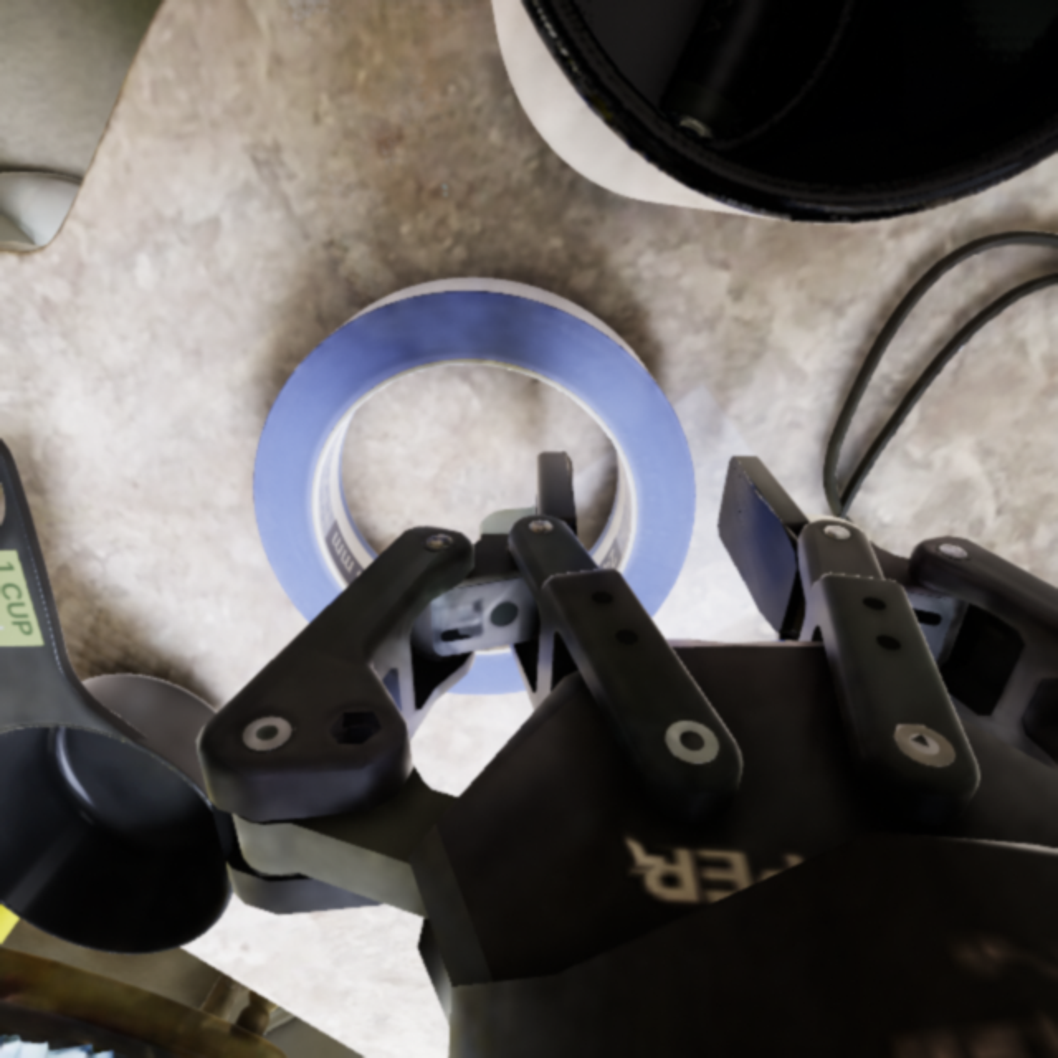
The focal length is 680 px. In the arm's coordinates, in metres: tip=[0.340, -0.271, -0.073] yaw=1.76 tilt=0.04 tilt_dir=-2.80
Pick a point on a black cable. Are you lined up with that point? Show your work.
Black cable: pixel (1040, 237)
Where the gripper would land: (629, 463)
Error right in the picture ≈ 0.090 m
Error up in the picture ≈ 0.061 m
Picture right, in the arm's axes = (cos(yaw), sin(yaw)) = (cos(1.76), sin(1.76)) = (-0.188, 0.982)
Picture up, in the arm's axes = (-sin(yaw), cos(yaw)) = (-0.982, -0.188)
Move = error right × picture right + error up × picture up = 0.090 × (-0.188, 0.982) + 0.061 × (-0.982, -0.188) = (-0.077, 0.077) m
Target = tip + move = (0.340, -0.271) + (-0.077, 0.077) = (0.263, -0.194) m
Distance to move = √((-0.077)² + 0.077²) = 0.109 m
Lined up (within 0.02 m)? 0.109 ≥ 0.02, so no
